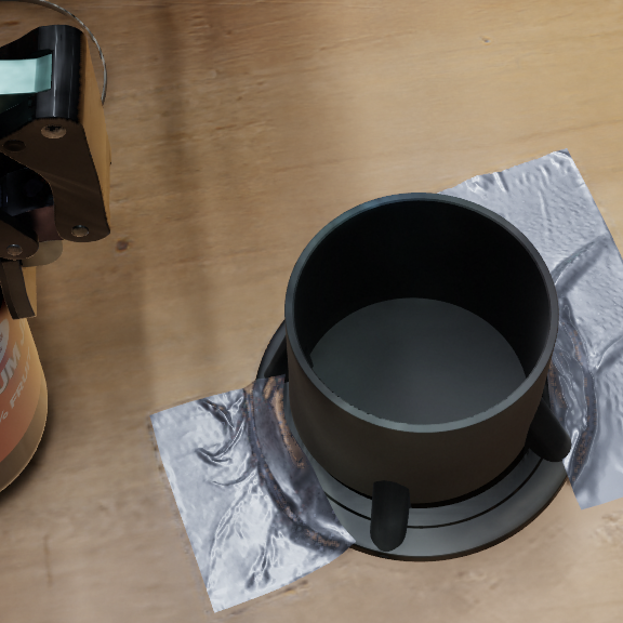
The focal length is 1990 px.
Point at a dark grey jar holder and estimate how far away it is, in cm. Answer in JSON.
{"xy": [373, 365], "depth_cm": 64.4}
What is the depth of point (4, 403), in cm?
58.0
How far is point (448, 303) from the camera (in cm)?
65.4
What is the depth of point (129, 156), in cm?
69.3
